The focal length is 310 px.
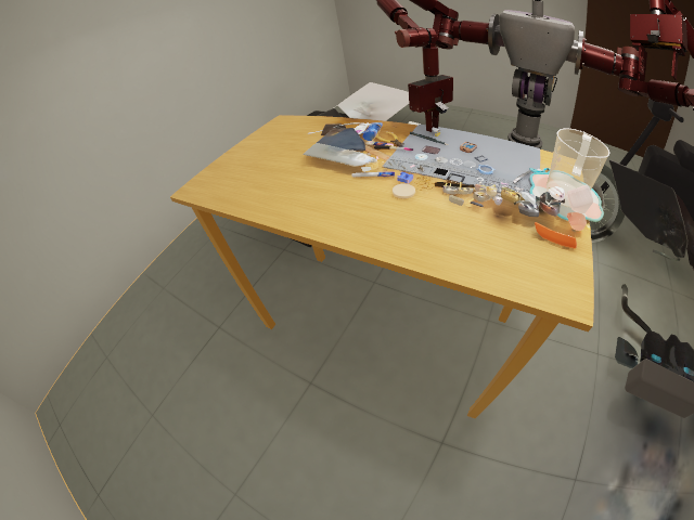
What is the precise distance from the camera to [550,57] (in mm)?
747

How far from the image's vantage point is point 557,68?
0.77m

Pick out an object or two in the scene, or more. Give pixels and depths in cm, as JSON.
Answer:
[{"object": "orange slab", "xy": [545, 235], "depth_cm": 55.1}, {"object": "grey work mat", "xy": [511, 160], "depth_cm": 76.6}, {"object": "dark cloth", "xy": [337, 139], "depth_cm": 91.8}, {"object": "watch", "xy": [526, 209], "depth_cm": 57.5}]

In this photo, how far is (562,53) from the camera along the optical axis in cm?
71.0

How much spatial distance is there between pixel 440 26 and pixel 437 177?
744mm

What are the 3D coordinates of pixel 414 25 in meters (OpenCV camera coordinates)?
(0.189, -0.656, 0.675)

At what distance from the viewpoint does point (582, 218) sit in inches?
20.67

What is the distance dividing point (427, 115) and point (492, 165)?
0.26 metres

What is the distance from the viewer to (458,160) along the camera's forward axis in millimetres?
786

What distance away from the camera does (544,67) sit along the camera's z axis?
79.0 cm

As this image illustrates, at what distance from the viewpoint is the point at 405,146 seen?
87.7cm

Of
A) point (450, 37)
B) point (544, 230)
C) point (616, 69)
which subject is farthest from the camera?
point (450, 37)

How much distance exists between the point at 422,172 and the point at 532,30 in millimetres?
706

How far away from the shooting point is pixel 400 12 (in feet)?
2.25

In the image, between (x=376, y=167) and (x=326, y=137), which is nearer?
(x=376, y=167)

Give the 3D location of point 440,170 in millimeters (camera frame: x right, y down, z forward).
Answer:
(246, -235, 762)

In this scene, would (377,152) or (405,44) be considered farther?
(377,152)

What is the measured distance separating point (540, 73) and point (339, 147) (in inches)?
32.18
